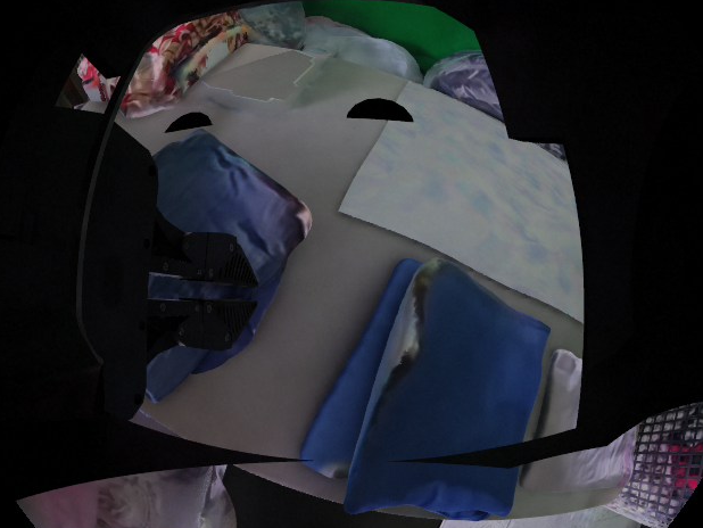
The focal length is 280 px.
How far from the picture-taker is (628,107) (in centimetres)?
0.8

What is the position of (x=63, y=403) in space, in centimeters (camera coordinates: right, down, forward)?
(-1.7, 0.8, 0.9)

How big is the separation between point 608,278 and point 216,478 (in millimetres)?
626

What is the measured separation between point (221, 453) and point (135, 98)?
1.655ft

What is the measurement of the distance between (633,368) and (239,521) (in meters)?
0.80

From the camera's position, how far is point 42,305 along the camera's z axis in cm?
1.4

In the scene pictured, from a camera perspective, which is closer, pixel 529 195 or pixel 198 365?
pixel 198 365

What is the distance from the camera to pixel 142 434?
0.01m

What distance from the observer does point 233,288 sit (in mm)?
190

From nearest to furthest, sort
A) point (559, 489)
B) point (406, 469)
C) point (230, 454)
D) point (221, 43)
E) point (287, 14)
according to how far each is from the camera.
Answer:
point (230, 454) → point (406, 469) → point (559, 489) → point (221, 43) → point (287, 14)

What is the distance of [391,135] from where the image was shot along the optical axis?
13.77 inches

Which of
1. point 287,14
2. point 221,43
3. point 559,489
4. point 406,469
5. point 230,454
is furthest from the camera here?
point 287,14

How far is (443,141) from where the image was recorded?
36.2cm

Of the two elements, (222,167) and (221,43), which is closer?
(222,167)

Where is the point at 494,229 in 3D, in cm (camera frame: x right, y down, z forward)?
(17.5, -4.3, 31.4)

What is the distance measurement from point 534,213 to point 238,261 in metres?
0.38

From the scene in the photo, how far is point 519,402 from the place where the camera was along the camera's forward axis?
0.22 metres

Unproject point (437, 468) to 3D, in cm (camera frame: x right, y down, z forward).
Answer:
(6.5, 15.4, 16.7)

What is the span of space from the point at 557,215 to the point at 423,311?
1.049ft

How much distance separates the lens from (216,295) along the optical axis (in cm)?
18.9

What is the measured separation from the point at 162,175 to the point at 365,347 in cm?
26.1

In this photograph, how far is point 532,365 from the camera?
234 mm

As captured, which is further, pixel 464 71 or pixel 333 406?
pixel 464 71
